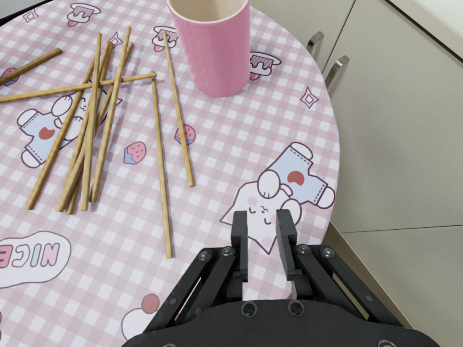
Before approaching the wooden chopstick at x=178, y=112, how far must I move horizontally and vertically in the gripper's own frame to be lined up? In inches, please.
The sideways and vertical offset from the gripper's axis to the wooden chopstick at x=178, y=112 is 3.9 inches left and 0.6 inches up.
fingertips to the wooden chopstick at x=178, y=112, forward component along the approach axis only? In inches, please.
7.7 inches along the approach axis.
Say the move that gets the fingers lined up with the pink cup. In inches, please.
Needs 1.6 inches left and 4.1 inches up to point at the pink cup.
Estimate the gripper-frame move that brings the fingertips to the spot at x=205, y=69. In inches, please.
The fingertips need to go 2.2 inches left, 2.7 inches up and 7.3 inches forward.
